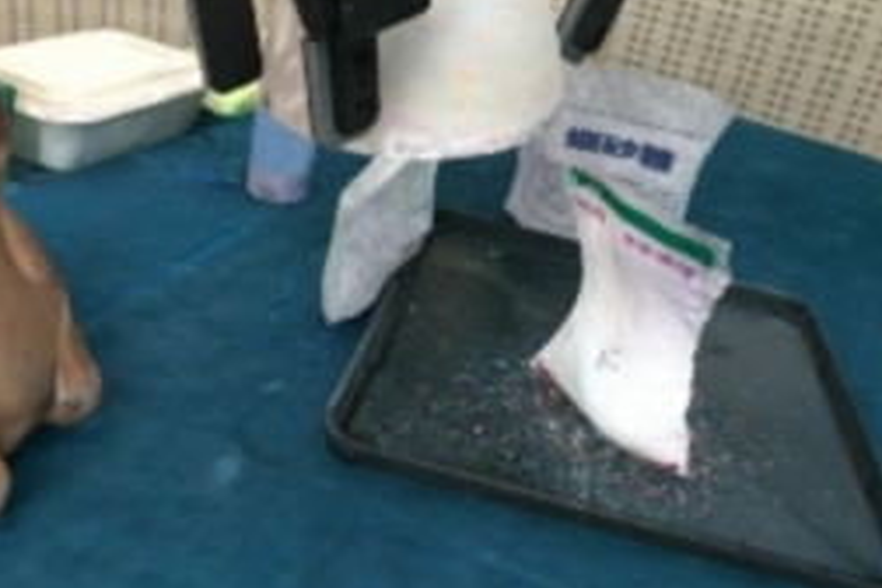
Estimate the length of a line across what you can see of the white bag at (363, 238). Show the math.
Real size ≈ 5.0 cm
Opposite edges: (333, 232), (416, 250)
Apparent size = √((416 - 333)² + (250 - 232)²) = 85 px
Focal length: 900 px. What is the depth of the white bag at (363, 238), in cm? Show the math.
Distance from the camera = focal length · real size / apparent size = 900 · 5.0 / 85 = 52.9 cm
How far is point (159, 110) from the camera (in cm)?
67.3
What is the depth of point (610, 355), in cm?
44.9
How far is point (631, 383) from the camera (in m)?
0.441
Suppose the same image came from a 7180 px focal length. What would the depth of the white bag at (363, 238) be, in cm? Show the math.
Distance from the camera = focal length · real size / apparent size = 7180 · 5.0 / 85 = 422.4 cm
